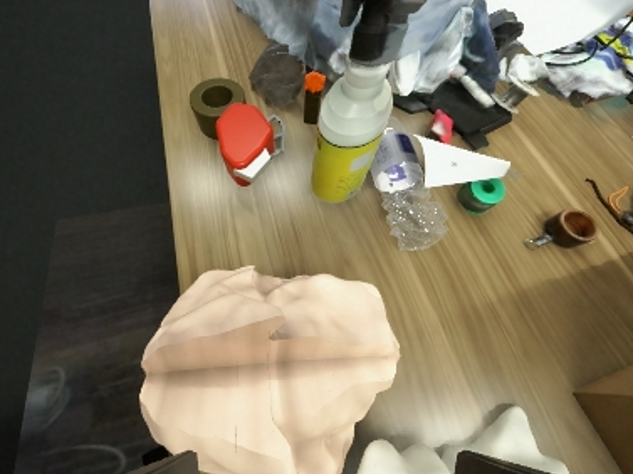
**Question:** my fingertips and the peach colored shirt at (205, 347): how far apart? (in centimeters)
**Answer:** 14.0 centimetres

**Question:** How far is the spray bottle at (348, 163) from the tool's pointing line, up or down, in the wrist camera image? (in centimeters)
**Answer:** up 9.2 centimetres

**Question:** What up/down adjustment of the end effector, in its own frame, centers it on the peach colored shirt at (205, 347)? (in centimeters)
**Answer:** down 4.0 centimetres

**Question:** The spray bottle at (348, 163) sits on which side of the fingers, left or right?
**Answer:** right

